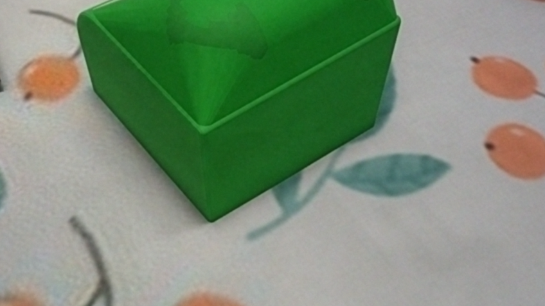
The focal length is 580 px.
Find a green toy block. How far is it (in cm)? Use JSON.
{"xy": [294, 4], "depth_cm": 12.8}
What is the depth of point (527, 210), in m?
0.167
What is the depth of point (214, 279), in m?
0.154
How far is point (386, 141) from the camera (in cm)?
18.1
